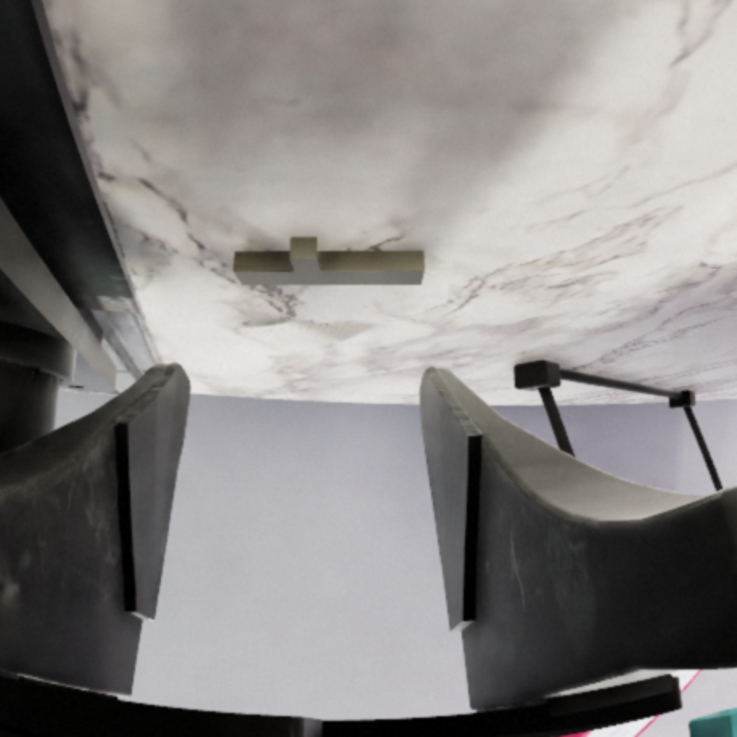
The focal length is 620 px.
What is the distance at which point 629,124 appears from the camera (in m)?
0.085

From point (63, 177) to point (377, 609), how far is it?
449mm

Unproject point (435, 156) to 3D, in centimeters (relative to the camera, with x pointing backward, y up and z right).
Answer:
(-9.7, 3.4, 1.1)

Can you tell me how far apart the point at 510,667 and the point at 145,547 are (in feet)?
0.239

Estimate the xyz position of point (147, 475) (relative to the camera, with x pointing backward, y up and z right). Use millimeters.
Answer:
(-117, -22, -43)

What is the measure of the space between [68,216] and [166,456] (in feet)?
0.184

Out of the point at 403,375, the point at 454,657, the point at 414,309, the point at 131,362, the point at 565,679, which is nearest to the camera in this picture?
the point at 565,679

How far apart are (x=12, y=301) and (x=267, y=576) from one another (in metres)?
0.393

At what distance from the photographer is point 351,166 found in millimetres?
100

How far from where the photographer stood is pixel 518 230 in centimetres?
12.8

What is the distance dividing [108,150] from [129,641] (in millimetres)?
95

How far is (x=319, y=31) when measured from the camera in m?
0.066

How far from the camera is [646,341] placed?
247 millimetres

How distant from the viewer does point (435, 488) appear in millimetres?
138

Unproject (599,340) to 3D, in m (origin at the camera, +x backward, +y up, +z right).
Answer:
(-0.240, 0.009, 0.094)

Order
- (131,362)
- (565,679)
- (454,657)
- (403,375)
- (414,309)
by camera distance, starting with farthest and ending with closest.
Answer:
(454,657) → (131,362) → (403,375) → (414,309) → (565,679)

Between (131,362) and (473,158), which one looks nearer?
(473,158)

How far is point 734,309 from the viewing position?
0.199 meters

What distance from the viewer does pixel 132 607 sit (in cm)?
11.0

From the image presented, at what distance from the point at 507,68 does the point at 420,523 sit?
0.455 meters

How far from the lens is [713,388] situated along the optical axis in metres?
0.432

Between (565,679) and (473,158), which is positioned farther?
(473,158)

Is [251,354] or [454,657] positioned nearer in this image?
[251,354]
